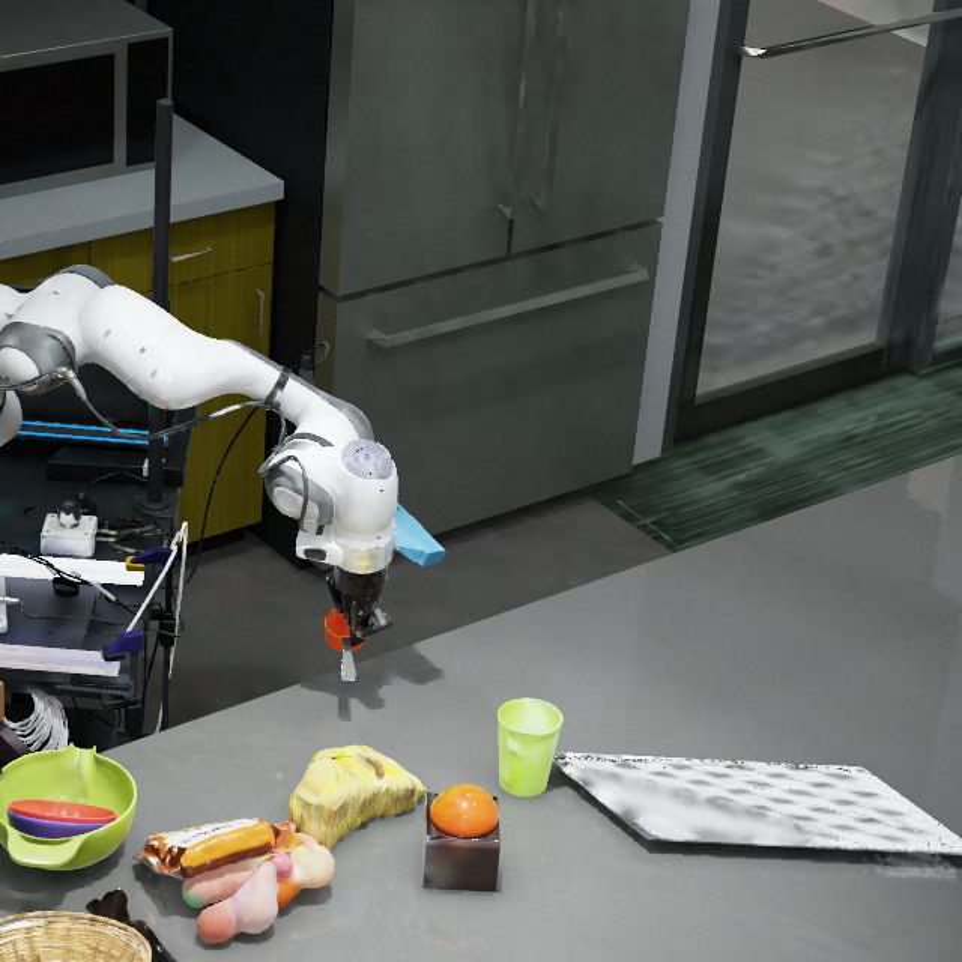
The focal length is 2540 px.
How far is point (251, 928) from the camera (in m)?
3.114
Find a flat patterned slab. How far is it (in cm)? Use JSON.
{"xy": [850, 821], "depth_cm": 340.6}
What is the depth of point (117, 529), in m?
4.103
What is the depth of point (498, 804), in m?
3.289
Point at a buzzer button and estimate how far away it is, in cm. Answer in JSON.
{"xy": [451, 821], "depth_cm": 321.4}
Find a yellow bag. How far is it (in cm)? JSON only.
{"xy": [352, 798], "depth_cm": 330.6}
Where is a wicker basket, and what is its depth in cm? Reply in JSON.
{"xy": [38, 941], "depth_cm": 303.2}
